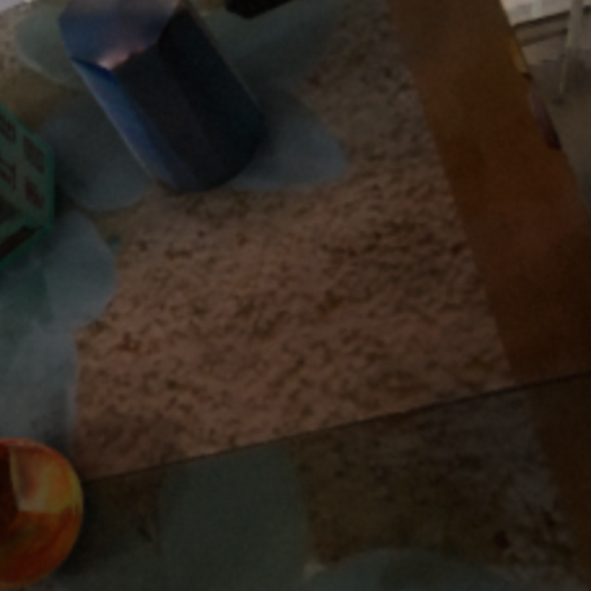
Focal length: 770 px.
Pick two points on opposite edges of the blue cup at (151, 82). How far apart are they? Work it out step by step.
True size ≈ 6.7 cm
Endpoints: (106, 113), (217, 39)
Apparent size = √((217 − 106)² + (113 − 39)²) = 133 px
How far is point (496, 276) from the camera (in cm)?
36.8
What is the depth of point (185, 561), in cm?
35.9
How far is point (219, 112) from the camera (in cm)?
39.4
